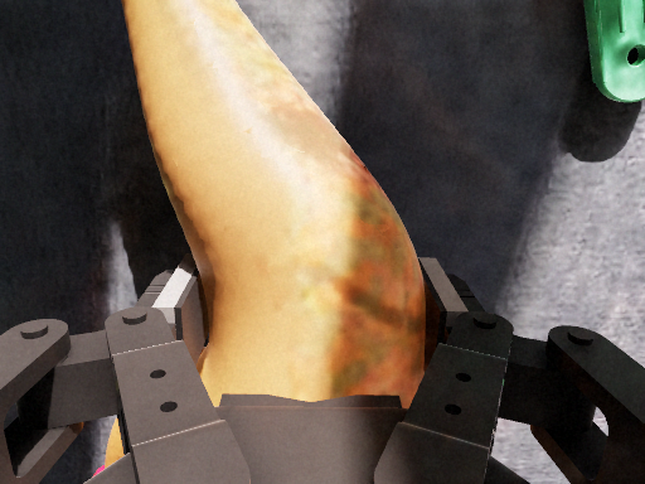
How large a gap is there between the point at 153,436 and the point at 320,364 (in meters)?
0.055

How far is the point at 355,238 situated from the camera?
4.58 inches

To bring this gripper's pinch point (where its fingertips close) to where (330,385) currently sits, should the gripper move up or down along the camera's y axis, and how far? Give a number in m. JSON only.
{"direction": "down", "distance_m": 0.020}

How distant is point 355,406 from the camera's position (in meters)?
0.087

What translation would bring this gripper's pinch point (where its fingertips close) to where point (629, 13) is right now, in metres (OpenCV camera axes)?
(0.102, -0.087, 0.010)

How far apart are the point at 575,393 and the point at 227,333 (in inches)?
3.15

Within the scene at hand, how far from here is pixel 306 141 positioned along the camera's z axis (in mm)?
121

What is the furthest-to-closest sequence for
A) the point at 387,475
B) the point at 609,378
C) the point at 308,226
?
the point at 308,226 > the point at 609,378 > the point at 387,475

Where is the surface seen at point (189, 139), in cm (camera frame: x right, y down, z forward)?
(-3.1, -2.4, 11.9)

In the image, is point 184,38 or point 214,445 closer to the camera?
point 214,445

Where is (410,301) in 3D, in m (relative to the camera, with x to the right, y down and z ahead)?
(0.021, 0.015, 0.125)

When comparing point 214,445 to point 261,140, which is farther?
point 261,140

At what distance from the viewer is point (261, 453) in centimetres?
7.5

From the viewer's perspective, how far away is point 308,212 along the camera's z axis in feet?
0.376

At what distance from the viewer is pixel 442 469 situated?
0.203ft

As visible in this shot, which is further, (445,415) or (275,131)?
(275,131)

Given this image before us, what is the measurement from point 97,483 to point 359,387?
2.57 inches

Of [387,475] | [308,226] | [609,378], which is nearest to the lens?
[387,475]

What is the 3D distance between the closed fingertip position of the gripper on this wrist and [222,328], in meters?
0.033

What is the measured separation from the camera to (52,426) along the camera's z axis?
10.5 centimetres

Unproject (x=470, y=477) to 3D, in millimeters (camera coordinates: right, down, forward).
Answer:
(17, 28, 61)

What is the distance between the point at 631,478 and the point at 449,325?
4.6cm

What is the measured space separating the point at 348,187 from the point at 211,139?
3.3cm

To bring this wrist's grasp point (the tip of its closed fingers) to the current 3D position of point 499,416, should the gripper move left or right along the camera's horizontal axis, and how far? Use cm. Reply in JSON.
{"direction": "right", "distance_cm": 4.2}

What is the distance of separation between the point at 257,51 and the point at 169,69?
0.87 inches

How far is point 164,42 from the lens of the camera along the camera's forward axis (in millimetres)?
122

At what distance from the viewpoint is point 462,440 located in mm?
70
